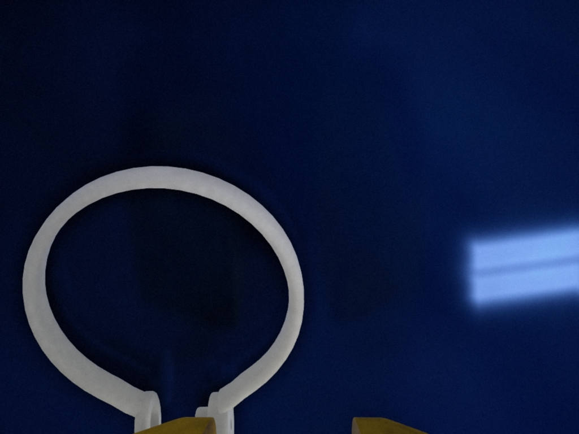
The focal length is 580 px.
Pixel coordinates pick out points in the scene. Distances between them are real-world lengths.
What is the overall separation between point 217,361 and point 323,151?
0.046 metres

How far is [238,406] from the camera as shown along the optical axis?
0.114m

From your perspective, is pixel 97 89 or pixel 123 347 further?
pixel 123 347

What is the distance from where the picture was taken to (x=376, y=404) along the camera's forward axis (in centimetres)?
11.5

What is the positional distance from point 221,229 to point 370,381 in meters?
0.043

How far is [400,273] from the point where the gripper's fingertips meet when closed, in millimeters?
34

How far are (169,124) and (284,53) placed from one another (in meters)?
0.020

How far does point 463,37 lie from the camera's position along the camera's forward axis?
0.083 meters

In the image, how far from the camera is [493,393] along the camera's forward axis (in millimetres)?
114

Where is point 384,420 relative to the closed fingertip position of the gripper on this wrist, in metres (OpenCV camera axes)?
(0.015, -0.006, -0.007)

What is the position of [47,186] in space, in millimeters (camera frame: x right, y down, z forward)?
(-39, -5, 93)

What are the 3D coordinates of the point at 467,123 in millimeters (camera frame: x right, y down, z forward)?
(27, -14, 89)

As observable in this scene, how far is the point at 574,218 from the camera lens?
0.097 meters

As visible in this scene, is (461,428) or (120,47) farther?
(461,428)

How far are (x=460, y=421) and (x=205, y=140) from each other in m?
0.076

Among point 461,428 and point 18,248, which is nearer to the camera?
point 18,248

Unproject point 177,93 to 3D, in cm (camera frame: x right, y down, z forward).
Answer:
(-1.7, -1.8, 8.6)

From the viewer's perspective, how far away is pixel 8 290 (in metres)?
0.101

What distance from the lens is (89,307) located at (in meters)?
0.103

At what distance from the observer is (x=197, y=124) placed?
88 millimetres

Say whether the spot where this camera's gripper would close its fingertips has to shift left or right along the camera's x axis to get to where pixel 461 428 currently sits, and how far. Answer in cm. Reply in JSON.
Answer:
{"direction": "right", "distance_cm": 3.6}

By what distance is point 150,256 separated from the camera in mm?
99

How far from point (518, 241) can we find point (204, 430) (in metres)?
0.059
